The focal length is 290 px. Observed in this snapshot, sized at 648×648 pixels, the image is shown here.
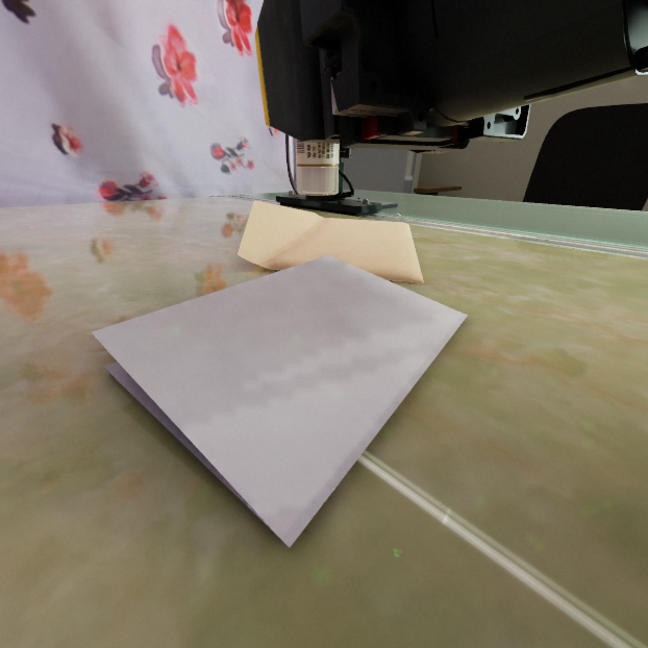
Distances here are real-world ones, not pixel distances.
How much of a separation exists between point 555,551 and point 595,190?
1.894m

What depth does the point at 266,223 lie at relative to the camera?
0.265m

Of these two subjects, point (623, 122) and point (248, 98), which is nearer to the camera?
point (248, 98)

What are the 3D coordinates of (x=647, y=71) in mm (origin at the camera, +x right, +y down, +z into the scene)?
(77, -60, 68)

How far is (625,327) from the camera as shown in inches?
5.38

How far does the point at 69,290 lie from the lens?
6.32 inches

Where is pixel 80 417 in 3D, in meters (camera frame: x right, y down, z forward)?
(-0.067, 0.026, 0.082)

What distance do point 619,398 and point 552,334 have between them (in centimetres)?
4.1

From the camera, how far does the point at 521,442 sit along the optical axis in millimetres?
77

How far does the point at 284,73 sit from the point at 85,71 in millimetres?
606

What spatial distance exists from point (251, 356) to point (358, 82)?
8.2 centimetres

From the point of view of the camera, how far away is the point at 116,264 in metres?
0.203

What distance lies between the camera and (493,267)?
0.716ft

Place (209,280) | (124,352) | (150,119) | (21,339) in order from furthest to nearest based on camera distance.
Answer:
1. (150,119)
2. (209,280)
3. (21,339)
4. (124,352)

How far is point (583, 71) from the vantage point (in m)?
0.067

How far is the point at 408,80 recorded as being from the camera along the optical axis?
89mm

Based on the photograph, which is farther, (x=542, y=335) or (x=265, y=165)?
(x=265, y=165)
